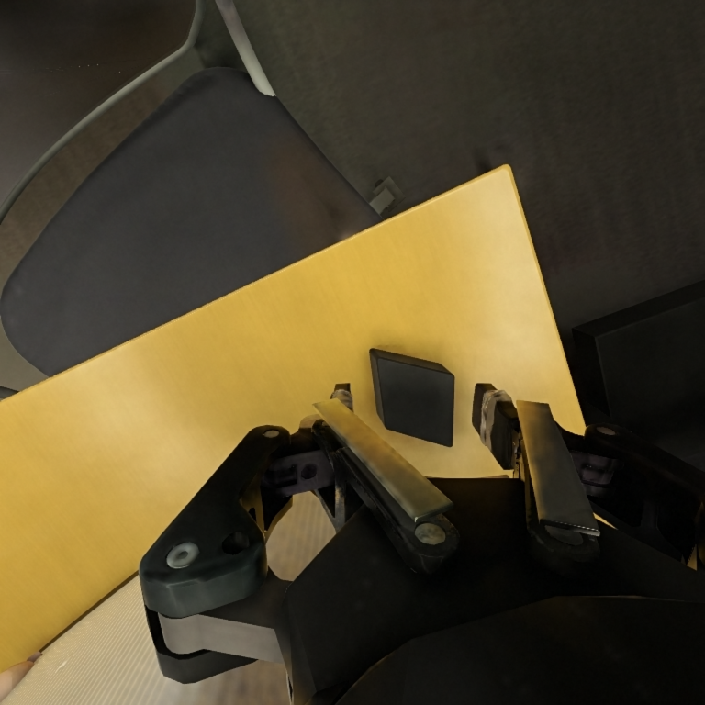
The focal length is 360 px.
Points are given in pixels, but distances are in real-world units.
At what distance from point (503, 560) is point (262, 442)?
0.231 ft

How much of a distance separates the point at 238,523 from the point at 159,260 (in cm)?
42.1

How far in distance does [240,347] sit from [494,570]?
0.589 feet

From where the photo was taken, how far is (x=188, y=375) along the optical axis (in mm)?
219

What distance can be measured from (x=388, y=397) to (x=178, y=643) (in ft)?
0.49

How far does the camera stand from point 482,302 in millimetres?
208

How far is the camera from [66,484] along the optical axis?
239mm

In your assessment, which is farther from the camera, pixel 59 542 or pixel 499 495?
pixel 59 542

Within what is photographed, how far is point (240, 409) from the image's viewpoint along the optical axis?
226 mm

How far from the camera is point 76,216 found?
0.40m

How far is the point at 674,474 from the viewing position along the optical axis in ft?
0.30

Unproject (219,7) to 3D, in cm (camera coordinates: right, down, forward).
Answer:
(-10.5, -27.2, 28.0)

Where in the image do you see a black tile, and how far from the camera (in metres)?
(425,396), 0.205 metres

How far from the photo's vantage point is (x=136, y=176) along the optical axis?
0.38 metres

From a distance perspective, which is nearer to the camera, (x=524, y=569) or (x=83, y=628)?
(x=524, y=569)

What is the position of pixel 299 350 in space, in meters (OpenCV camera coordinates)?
(-0.032, -0.001, 0.215)

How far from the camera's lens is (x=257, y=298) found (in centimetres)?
20.6

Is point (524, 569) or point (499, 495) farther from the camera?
point (499, 495)
